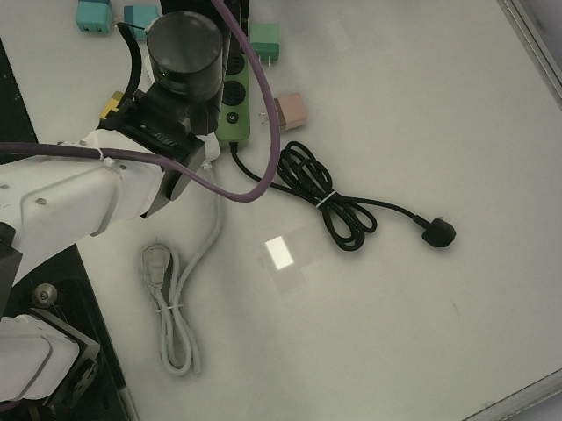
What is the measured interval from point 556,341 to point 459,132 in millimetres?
307

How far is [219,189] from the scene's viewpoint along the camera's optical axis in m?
0.364

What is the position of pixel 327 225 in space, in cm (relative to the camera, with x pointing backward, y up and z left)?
(-65.5, -2.0, -6.0)

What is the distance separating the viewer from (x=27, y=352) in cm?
36.7

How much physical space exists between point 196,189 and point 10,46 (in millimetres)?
330

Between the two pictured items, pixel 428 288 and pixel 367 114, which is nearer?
pixel 428 288

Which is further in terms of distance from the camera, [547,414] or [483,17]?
[483,17]

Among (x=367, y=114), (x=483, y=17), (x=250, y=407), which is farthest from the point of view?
(x=483, y=17)

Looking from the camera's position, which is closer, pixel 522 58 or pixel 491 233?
pixel 491 233

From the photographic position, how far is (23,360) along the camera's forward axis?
36.5 centimetres

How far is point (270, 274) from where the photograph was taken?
64.8cm

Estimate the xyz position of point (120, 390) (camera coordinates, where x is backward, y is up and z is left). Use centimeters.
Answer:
(-60.6, -21.8, 19.4)

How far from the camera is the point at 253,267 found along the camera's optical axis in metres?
0.648

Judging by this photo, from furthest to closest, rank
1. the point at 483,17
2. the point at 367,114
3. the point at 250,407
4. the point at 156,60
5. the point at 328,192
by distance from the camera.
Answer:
1. the point at 483,17
2. the point at 367,114
3. the point at 328,192
4. the point at 250,407
5. the point at 156,60

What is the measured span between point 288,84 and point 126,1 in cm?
26.3

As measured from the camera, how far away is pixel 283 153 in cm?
66.7

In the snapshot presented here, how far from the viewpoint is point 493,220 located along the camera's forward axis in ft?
2.257

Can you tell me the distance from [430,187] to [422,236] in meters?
0.076

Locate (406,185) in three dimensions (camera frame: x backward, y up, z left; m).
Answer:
(-0.690, 0.034, -0.172)

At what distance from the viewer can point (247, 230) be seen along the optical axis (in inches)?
25.94

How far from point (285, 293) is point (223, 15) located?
414 mm

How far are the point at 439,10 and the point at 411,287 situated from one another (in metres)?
0.421

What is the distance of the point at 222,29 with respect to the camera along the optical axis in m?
0.470
